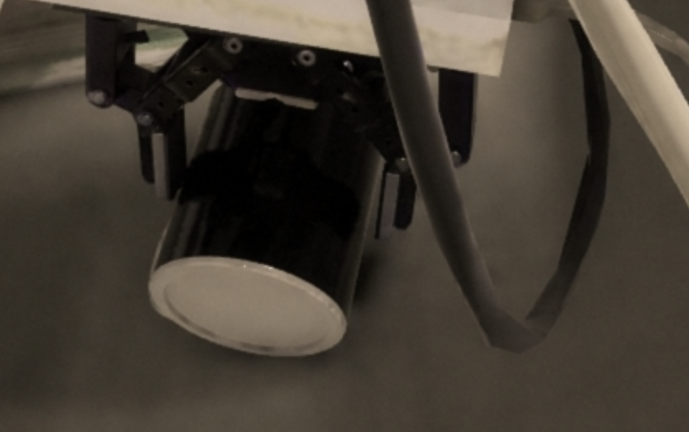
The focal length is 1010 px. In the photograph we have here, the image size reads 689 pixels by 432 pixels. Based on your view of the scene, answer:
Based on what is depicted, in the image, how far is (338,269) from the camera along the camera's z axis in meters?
0.392

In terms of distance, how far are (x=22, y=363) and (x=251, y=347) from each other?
122mm

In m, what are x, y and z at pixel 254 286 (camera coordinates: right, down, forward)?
(-0.035, 0.027, 0.387)

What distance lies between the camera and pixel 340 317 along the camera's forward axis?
393 millimetres

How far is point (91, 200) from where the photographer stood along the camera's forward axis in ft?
1.727

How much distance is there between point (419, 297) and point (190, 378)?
107 millimetres

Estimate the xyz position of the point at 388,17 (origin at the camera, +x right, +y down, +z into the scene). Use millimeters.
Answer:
(4, -19, 97)

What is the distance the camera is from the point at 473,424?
39.1 cm

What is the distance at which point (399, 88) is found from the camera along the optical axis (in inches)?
4.00

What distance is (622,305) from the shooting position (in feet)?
1.315

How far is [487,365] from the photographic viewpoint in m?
0.404

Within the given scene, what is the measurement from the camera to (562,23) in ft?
1.625

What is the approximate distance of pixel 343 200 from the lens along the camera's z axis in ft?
1.323

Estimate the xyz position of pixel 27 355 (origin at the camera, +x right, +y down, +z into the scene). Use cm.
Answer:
(-15.2, 6.7, 48.0)
